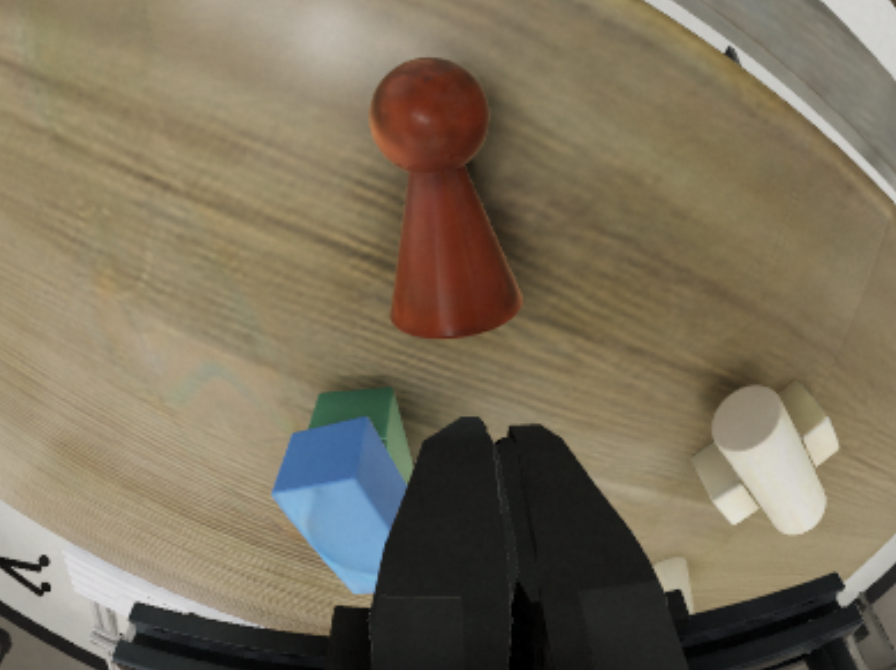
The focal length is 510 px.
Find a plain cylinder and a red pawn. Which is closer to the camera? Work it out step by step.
Plain cylinder: at (740, 429), depth ≈ 15.8 cm
Red pawn: at (429, 143), depth ≈ 12.1 cm
Comparison: 12.1 < 15.8
Closer to the camera: red pawn
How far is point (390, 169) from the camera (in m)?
0.155
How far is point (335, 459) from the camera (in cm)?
14.1
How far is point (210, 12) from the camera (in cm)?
13.4
